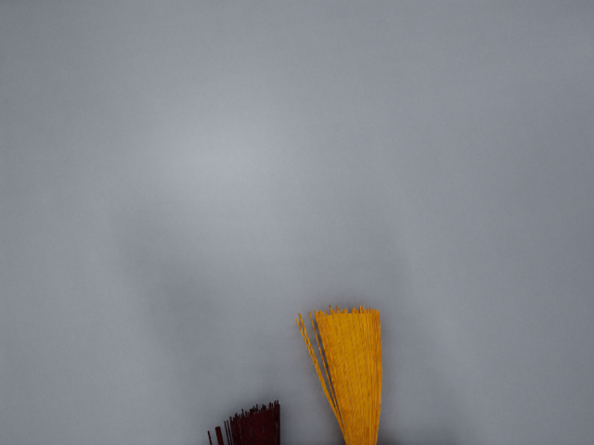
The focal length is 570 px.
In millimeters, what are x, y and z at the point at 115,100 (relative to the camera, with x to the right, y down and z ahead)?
(-73, -49, 232)

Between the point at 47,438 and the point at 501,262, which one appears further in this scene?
the point at 501,262

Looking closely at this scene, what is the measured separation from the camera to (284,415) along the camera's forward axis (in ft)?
0.712

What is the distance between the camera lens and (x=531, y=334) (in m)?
0.230

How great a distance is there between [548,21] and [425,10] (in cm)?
5.5

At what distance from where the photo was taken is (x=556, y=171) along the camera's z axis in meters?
0.242

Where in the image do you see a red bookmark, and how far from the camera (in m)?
(266, 424), 0.211 m

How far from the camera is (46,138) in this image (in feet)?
0.746

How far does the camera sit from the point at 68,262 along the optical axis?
22.0 centimetres

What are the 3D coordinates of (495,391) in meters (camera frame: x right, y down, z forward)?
(0.078, 0.066, 0.225)

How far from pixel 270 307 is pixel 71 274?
3.05 inches

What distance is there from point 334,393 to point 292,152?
3.81 inches

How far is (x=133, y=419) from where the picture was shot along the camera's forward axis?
0.697ft

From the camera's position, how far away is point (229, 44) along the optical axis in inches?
9.45

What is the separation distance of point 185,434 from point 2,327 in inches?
3.11

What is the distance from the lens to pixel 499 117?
0.802ft

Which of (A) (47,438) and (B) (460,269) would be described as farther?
(B) (460,269)
